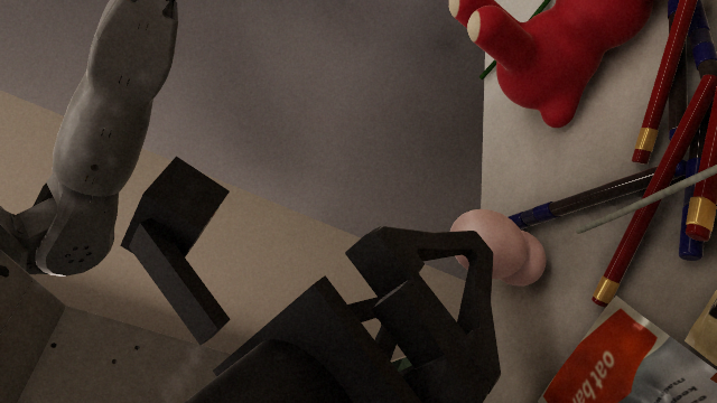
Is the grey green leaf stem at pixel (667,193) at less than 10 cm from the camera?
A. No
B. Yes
A
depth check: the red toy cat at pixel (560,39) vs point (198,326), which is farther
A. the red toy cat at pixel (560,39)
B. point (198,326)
A
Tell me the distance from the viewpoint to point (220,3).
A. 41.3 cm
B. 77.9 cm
B
